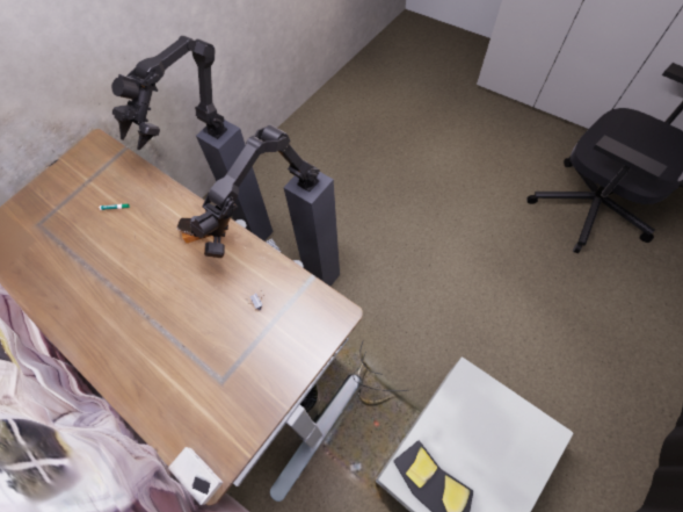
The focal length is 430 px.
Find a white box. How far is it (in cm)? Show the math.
Position in the image: (190, 469)
Endpoints: (177, 457), (213, 495)
Size in the image = sqrt((213 - 177)^2 + (495 - 457)^2) = 52 px
Actual size ≈ 14.4 cm
Distance = focal length * actual size / size in the image = 430 * 14.4 / 52 = 119.1 cm
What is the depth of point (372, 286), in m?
2.389
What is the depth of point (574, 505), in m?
1.822
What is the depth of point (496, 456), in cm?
167.6
